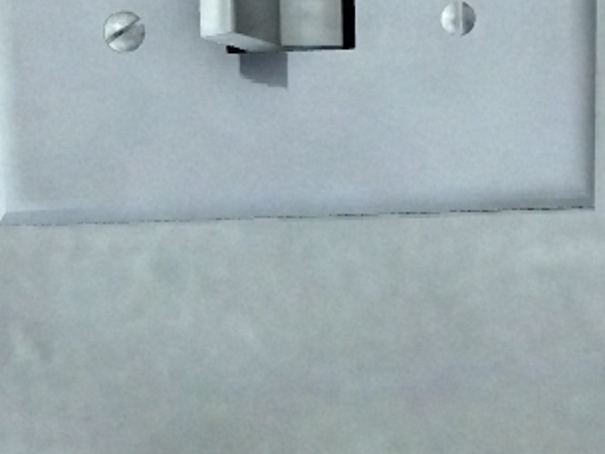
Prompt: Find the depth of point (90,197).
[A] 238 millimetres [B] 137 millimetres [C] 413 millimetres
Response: B

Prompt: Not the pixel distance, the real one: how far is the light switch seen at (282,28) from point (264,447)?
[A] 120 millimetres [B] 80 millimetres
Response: B

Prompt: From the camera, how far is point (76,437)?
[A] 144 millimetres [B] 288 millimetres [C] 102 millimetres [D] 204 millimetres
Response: A

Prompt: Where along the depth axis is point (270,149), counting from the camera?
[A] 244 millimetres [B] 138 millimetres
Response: B

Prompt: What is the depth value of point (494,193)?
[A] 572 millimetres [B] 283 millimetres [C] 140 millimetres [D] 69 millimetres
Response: C

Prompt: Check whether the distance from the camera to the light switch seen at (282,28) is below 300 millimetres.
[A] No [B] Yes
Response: B

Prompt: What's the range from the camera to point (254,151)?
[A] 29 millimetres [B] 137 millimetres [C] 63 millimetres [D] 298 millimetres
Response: B

